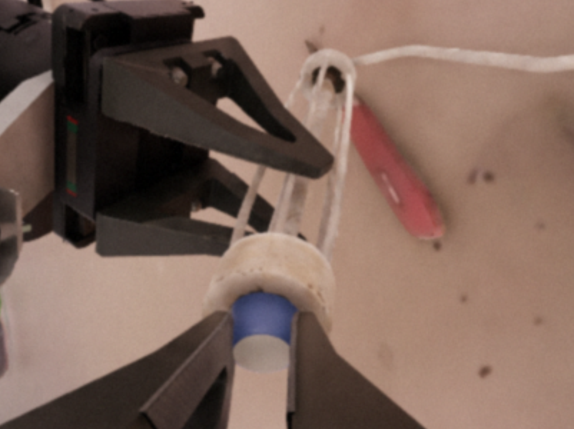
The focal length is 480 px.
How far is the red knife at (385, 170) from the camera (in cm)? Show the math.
Physical size ≈ 3.2 cm
Edge pixels: (373, 179), (406, 157)
Size in pixels = √((406 - 373)² + (179 - 157)²) = 40 px
Depth = focal length × physical size / size in pixels = 480 × 3.2 / 40 = 38.4 cm
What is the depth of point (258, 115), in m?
0.193
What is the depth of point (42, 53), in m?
0.197
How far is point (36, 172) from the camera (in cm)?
17.7
